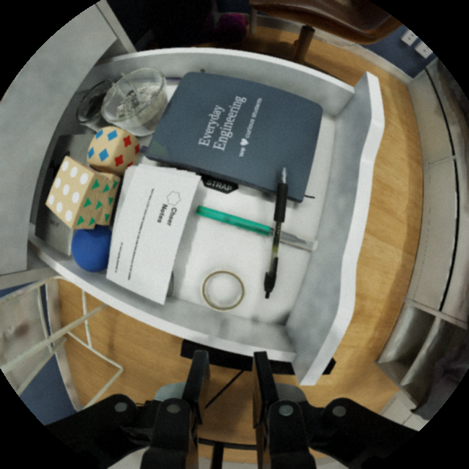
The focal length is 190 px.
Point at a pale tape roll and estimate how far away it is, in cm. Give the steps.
Pixel: (230, 307)
Edge pixels: (200, 290), (246, 290)
Apparent size = 246 - 200 = 46 px
Physical size ≈ 4.7 cm
Depth = focal length * physical size / apparent size = 190 * 4.7 / 46 = 19.4 cm
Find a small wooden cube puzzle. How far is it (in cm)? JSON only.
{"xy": [112, 154], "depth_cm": 15.7}
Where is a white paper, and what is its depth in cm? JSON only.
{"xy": [165, 215], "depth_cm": 17.3}
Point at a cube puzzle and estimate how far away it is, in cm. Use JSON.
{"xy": [83, 200], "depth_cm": 12.7}
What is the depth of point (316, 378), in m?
0.117
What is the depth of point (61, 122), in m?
0.211
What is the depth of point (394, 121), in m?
0.666
